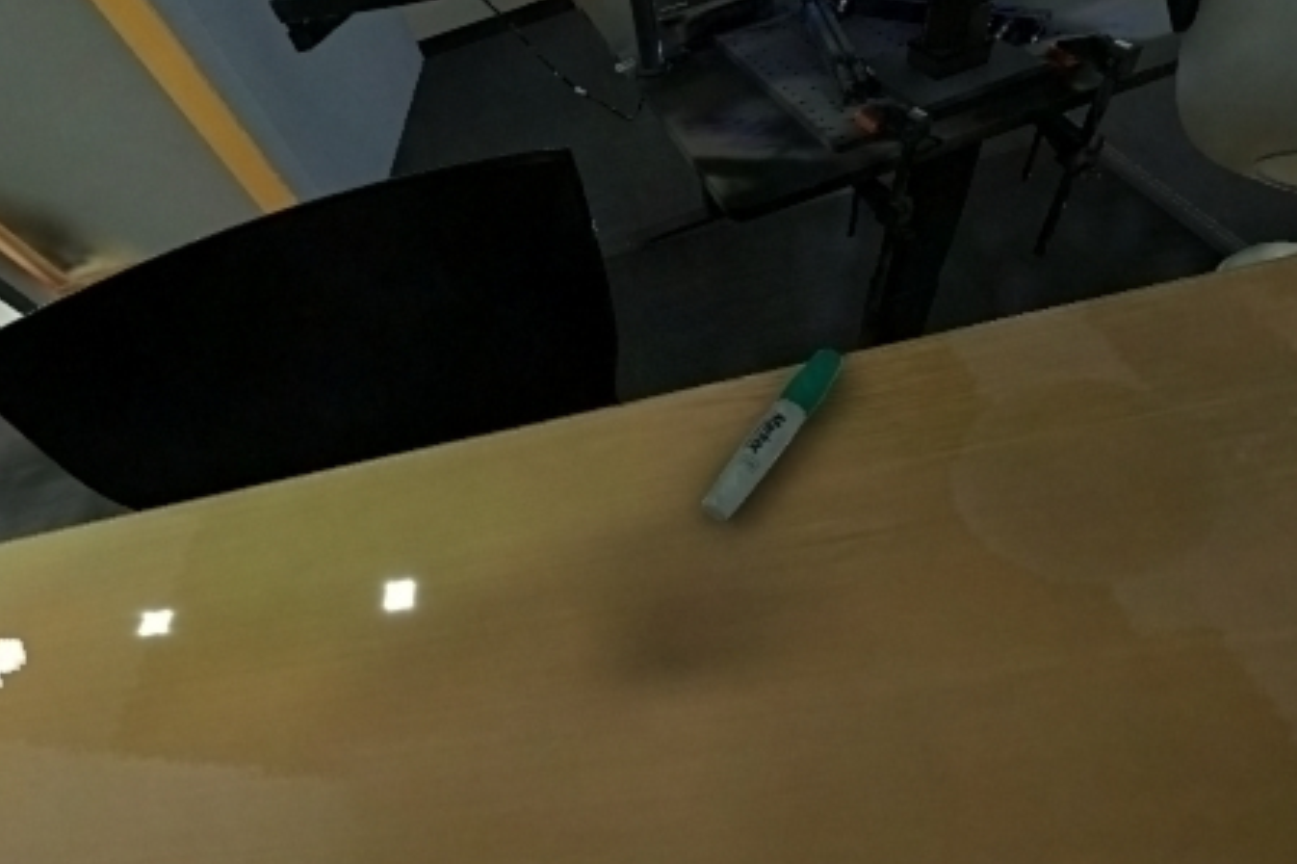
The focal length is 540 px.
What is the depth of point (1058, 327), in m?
0.34
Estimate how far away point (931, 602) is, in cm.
26.5
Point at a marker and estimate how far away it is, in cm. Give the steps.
Pixel: (778, 434)
Edges: (710, 516), (794, 405)
Span in the image = sqrt((794 - 710)**2 + (516 - 405)**2) = 139 px
True span ~ 8.6 cm
Distance from the camera = focal length * true span / span in the image = 540 * 8.6 / 139 = 33.4 cm
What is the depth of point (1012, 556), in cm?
26.8
